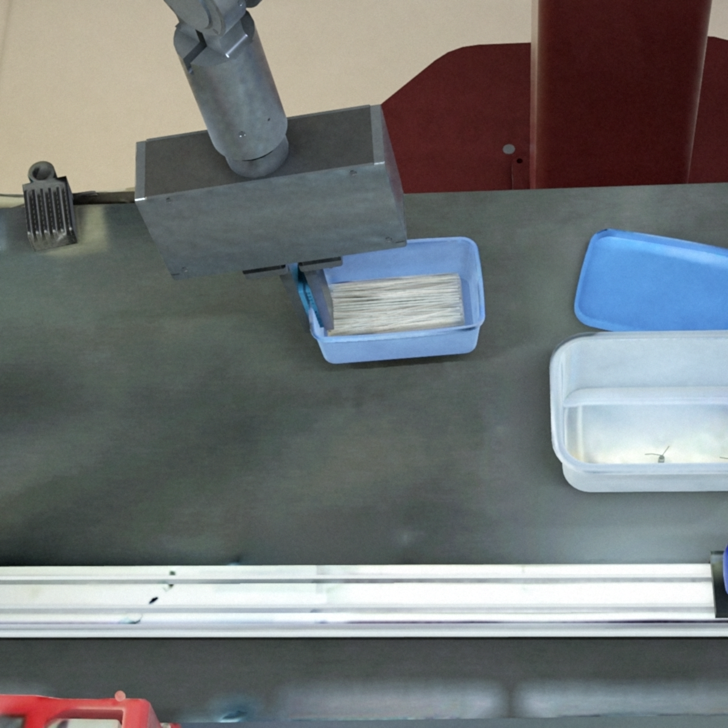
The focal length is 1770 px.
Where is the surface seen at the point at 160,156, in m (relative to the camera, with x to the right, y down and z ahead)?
(-0.117, -0.119, 1.013)

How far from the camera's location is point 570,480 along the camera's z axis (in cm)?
111.1

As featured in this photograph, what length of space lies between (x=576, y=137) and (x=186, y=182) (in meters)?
0.612

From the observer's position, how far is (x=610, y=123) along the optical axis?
4.975 feet

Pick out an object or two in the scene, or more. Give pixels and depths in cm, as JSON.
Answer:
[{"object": "blue tray", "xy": [357, 347], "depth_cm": 112.6}, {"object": "dark ribbed clamp", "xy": [46, 193], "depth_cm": 126.0}, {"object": "aluminium rail", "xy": [234, 600], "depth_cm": 105.2}]

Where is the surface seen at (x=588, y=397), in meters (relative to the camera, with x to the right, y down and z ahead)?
(0.146, 0.022, 1.150)

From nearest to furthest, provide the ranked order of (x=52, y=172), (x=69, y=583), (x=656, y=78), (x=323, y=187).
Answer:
(x=323, y=187), (x=69, y=583), (x=52, y=172), (x=656, y=78)

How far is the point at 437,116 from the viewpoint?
1.853 m

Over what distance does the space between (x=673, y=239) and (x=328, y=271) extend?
0.238m

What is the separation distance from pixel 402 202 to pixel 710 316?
24.7 cm

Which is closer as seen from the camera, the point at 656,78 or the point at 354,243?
the point at 354,243

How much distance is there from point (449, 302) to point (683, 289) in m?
0.162

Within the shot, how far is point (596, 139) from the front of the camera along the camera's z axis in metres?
1.535

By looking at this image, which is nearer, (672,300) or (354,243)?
(354,243)

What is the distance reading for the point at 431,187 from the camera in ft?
5.919

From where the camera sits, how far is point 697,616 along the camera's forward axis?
3.366ft

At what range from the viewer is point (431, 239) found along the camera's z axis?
114.7cm

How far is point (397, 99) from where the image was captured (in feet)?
6.129
